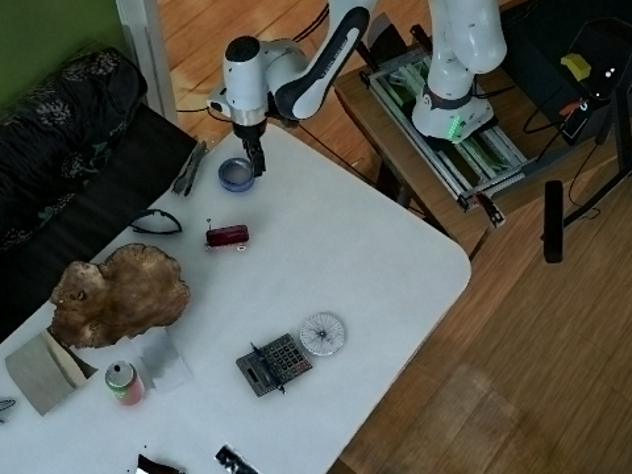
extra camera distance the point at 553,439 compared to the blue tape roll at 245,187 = 0.46 meters
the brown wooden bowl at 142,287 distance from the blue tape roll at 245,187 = 0.37 meters
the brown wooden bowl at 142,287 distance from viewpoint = 1.69 meters
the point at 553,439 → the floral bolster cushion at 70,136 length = 1.78 meters
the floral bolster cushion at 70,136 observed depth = 2.05 meters
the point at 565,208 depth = 2.79 meters
